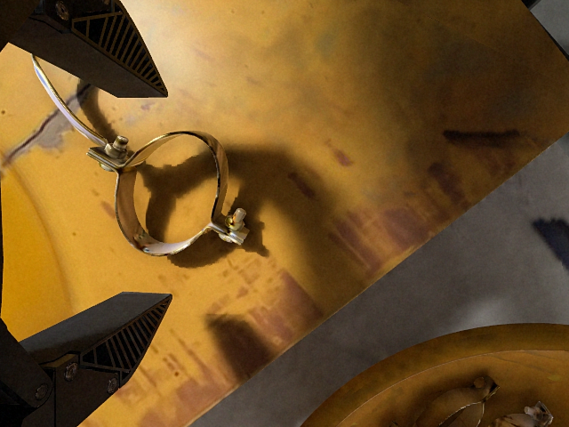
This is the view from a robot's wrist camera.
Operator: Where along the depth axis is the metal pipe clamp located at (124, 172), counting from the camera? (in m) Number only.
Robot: 0.19
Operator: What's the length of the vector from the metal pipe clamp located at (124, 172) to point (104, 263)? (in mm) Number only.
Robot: 70
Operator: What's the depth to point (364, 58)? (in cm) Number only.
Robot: 19
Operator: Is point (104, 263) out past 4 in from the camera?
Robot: yes
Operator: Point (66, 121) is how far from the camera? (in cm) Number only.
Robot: 22
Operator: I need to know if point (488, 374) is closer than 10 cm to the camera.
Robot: no
